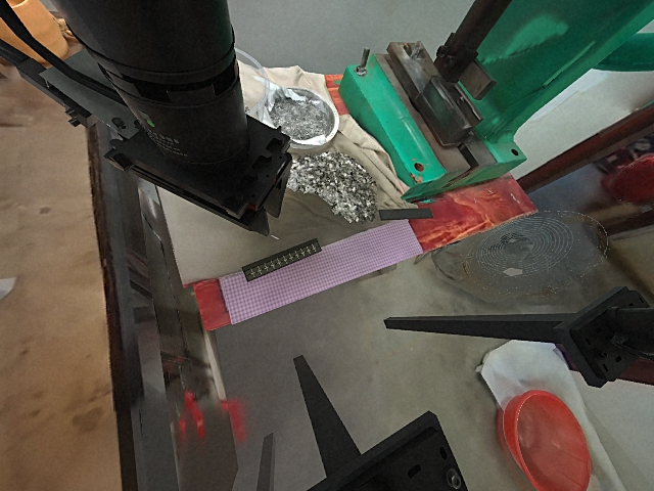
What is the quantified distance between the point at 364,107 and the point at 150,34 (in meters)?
0.325

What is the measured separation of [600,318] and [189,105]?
0.554 meters

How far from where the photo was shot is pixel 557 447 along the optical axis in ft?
2.852

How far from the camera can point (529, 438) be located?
866 millimetres

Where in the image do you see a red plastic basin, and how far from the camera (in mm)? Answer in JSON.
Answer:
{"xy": [557, 434], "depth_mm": 883}

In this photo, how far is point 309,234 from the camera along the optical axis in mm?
256

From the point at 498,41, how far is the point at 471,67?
0.350 feet

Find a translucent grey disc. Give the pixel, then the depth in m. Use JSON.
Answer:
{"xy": [505, 263], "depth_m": 0.808}

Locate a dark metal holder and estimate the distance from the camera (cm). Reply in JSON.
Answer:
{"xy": [444, 108], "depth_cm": 27.8}

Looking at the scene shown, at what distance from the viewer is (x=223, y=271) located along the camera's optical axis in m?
0.218

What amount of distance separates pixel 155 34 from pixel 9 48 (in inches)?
5.68

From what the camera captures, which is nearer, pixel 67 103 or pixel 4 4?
pixel 4 4

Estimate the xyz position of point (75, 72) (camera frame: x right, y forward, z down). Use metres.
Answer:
(-0.138, 0.106, -0.095)

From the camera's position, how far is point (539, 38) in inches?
10.01

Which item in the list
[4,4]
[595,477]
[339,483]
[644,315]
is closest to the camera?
[4,4]

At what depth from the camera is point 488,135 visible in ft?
1.069

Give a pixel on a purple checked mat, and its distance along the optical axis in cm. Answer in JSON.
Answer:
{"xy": [314, 279], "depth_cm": 23.6}

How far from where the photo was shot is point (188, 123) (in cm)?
9.4

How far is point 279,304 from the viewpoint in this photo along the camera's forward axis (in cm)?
21.8

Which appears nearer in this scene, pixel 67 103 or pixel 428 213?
pixel 67 103

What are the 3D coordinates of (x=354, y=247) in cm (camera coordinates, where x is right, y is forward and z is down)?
(3.7, 26.3, 0.2)

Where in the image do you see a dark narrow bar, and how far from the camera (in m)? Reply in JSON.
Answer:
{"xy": [282, 260], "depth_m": 0.229}
